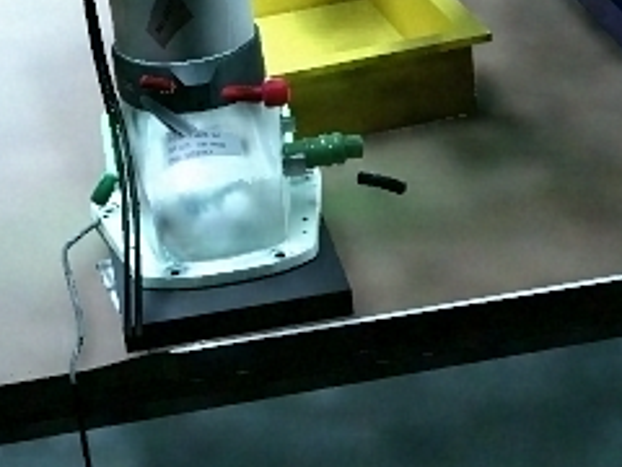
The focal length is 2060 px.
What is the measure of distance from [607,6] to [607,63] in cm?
7.6

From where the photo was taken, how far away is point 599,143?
5.761 feet

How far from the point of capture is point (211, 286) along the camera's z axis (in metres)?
1.546

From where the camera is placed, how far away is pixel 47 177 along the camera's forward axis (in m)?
1.805

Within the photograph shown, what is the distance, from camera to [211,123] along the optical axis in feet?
5.151

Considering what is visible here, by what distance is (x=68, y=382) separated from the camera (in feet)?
4.987

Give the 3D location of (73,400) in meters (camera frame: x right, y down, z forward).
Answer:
(-0.175, 0.123, 1.539)

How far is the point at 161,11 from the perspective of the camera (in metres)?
1.552

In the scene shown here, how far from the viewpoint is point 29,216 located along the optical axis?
5.704 ft

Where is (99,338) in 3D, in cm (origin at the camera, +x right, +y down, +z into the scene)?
(-15.7, 7.8, 154.1)

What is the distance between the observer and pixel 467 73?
1.819 m

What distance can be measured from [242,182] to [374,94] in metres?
0.287

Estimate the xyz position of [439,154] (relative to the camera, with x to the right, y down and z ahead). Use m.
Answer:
(0.110, -0.068, 1.769)

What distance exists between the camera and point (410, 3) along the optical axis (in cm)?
194.9
